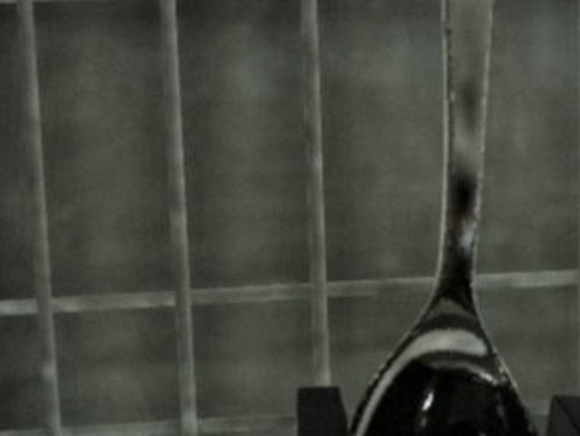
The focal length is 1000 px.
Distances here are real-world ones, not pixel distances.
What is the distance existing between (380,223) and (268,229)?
0.03 metres

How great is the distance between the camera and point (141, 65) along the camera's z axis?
0.22 metres

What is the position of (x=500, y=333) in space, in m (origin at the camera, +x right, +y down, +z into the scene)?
(0.047, 0.026, 0.228)

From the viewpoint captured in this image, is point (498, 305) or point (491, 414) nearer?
point (491, 414)

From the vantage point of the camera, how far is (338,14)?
220mm

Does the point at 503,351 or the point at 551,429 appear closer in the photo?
the point at 551,429

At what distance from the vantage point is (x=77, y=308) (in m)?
0.20

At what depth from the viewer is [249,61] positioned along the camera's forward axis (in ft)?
0.72

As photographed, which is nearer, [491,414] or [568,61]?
[491,414]

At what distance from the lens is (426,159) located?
22.4cm

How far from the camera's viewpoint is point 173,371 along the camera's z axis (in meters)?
0.22

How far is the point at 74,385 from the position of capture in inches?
8.69

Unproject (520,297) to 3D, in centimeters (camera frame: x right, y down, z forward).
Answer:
(5.2, 1.8, 22.7)

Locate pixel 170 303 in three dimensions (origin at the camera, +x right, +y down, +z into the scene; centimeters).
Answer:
(-2.4, 1.7, 19.9)

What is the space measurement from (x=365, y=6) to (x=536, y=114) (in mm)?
44

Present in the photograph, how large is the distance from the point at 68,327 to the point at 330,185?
6.6 centimetres

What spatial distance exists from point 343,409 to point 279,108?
3.42 inches

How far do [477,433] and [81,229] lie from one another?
0.10 m

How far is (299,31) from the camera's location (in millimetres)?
220

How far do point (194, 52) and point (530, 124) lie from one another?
0.247ft

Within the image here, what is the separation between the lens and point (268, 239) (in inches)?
8.78
